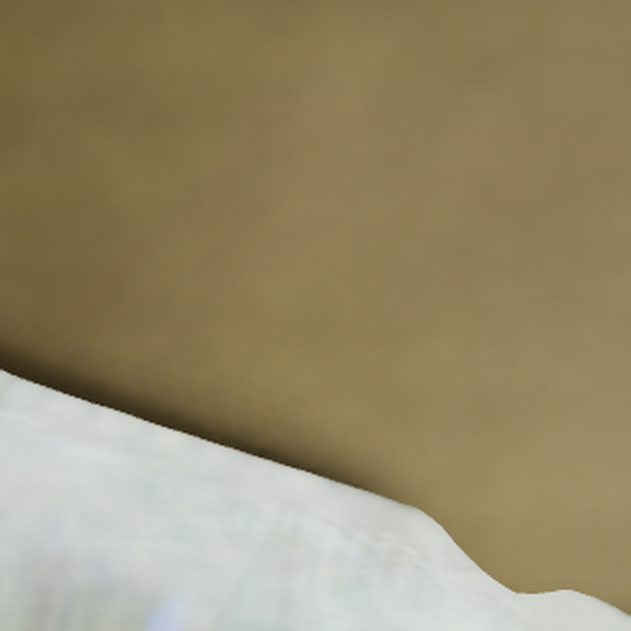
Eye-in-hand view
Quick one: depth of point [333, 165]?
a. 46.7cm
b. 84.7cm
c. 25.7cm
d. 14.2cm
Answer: d
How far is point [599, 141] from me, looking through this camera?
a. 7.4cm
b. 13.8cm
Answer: b
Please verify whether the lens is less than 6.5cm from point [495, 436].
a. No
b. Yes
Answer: a
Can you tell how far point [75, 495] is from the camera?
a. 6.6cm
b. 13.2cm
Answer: b
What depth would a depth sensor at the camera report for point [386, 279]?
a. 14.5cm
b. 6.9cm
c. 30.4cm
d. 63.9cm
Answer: a
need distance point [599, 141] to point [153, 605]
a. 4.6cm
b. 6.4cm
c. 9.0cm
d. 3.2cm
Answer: c
